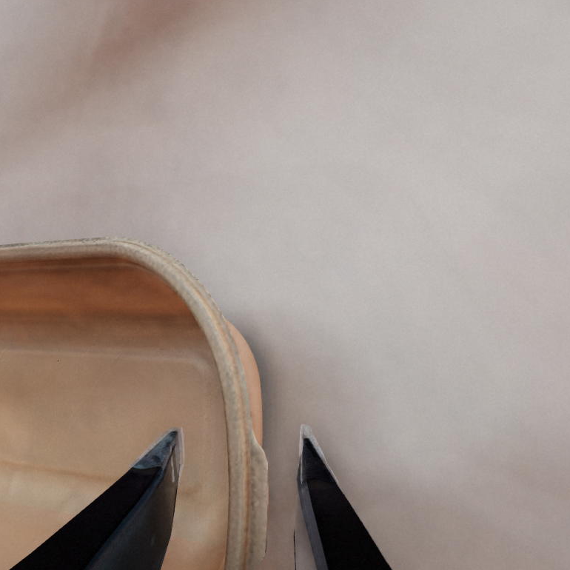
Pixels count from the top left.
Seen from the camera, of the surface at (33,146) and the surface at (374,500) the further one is the surface at (33,146).
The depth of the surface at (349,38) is 5.1 inches.
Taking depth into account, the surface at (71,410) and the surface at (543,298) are 6.8 inches apart.
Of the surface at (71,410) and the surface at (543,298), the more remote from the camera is the surface at (71,410).
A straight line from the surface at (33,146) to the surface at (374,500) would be 8.0 inches long.
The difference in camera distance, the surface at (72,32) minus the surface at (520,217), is 2.8 inches.
